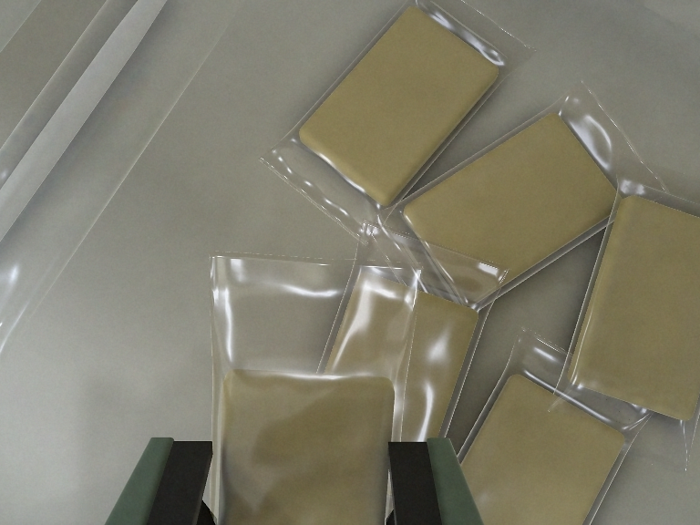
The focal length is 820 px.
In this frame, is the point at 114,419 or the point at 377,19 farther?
the point at 377,19

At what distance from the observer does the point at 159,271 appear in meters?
0.236

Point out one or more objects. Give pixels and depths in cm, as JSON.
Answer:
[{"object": "beige soap packet", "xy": [675, 303], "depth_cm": 21.8}]

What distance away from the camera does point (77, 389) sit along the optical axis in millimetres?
229

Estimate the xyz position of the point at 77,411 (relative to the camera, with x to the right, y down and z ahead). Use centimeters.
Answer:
(-7.6, 4.1, 22.8)

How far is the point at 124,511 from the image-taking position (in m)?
0.138

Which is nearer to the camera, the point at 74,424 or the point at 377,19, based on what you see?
the point at 74,424

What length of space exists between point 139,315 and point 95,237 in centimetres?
2.7

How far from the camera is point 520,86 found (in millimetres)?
247

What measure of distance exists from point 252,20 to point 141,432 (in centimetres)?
12.7

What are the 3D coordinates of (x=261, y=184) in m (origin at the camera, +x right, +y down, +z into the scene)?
(-0.026, -0.023, 0.242)

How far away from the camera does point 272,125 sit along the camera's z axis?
246 millimetres

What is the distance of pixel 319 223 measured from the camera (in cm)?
23.9

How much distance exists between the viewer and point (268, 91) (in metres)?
0.248

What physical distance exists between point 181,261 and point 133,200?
0.078 feet

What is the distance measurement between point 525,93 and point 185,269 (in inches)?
4.45

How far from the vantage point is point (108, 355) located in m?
0.231
